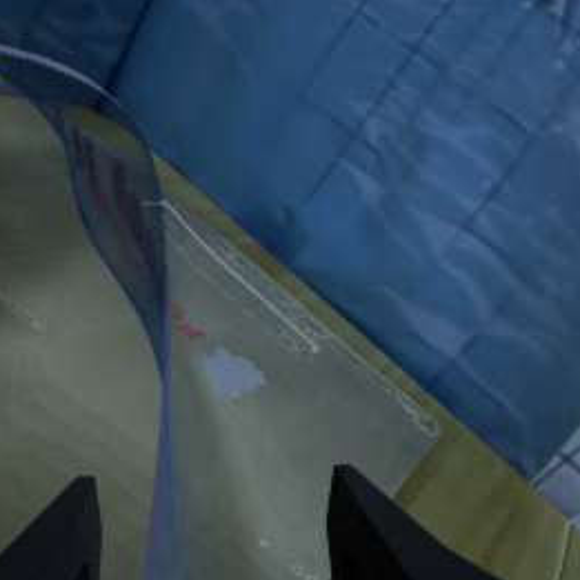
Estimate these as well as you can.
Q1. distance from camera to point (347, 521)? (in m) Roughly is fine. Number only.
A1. 0.10

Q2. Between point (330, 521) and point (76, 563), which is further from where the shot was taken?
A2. point (330, 521)

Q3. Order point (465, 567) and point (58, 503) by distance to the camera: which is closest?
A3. point (465, 567)

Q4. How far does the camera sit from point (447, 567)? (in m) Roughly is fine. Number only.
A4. 0.07

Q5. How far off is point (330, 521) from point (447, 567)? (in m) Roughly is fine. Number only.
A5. 0.04

